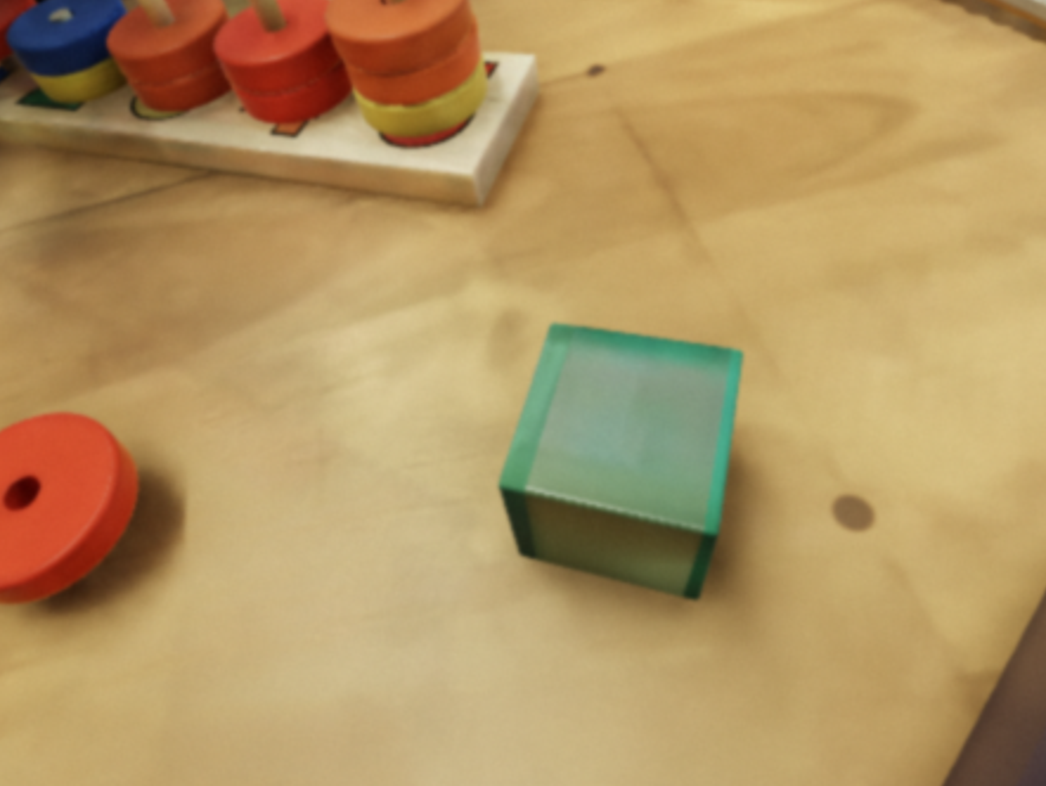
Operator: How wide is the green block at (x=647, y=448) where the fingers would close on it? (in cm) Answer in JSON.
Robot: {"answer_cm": 3.2}
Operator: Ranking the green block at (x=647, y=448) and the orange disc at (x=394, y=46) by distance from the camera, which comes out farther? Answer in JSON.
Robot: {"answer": "orange disc"}
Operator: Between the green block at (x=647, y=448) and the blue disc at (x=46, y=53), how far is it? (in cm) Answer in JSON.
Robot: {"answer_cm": 21.7}
